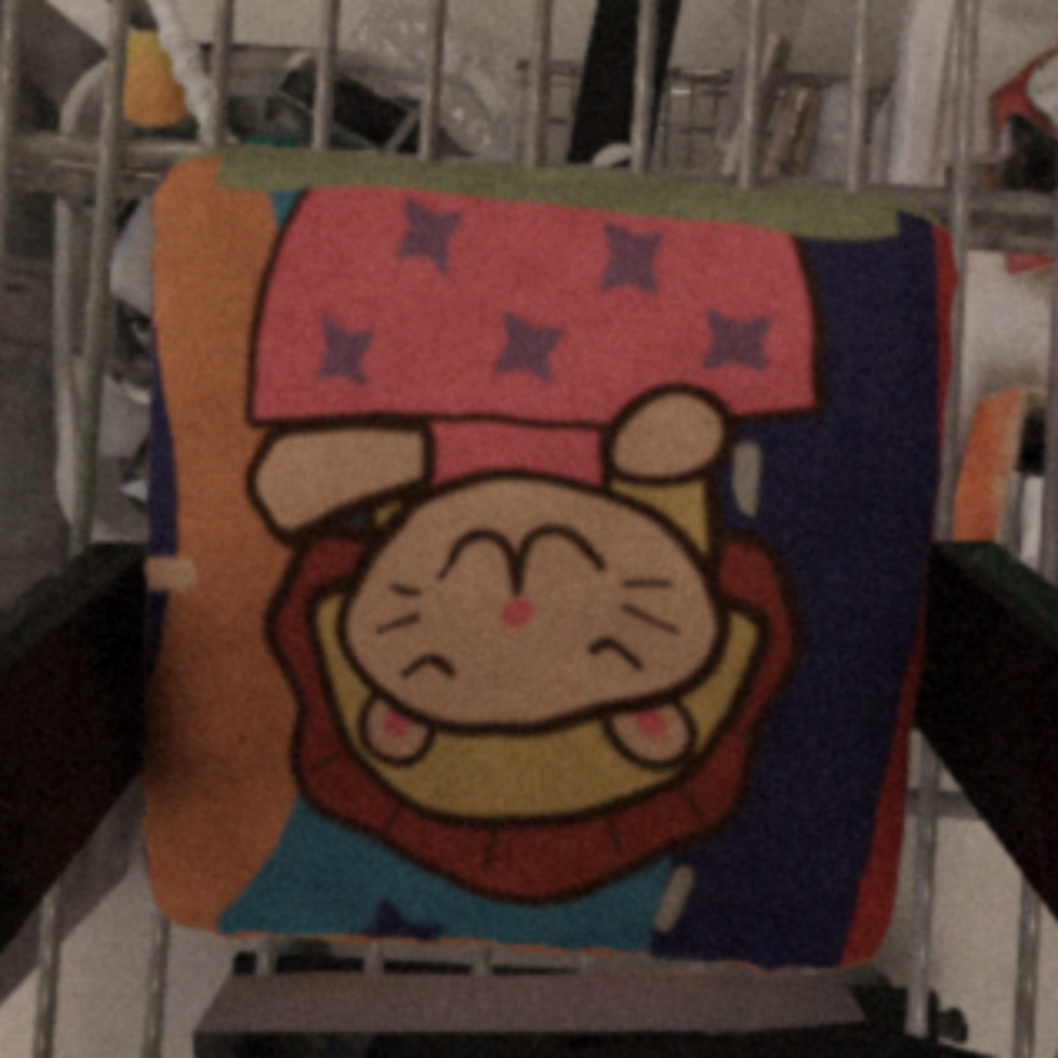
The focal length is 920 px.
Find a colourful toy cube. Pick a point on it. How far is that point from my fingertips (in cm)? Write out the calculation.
Where the fingertips would meet: at (547, 581), depth ≈ 11.9 cm
Colourful toy cube: at (475, 562), depth ≈ 9.0 cm
Forward = object depth − fingertip depth = 9.0 − 11.9 = -2.9 cm
Right of the fingertips ≈ -0.7 cm
Down from the fingertips ≈ -0.7 cm
Straight-line distance = √(forward² + right² + down²) = √((-2.9)² + (-0.7)² + (-0.7)²) = 3.1 cm
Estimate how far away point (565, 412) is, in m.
0.089
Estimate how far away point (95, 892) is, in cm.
82.2
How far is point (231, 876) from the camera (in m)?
0.091
